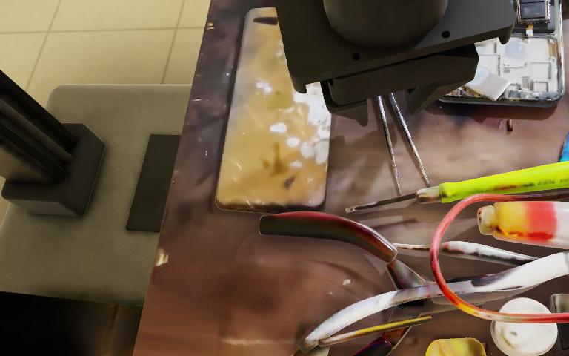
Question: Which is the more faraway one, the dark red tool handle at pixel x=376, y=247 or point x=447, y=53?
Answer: The dark red tool handle at pixel x=376, y=247.

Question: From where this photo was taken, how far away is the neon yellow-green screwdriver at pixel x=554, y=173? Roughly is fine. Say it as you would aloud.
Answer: Twenty-nine centimetres.

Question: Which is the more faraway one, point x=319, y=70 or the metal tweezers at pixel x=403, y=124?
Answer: The metal tweezers at pixel x=403, y=124.

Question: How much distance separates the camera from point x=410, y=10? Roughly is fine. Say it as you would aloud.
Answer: Twenty-one centimetres.

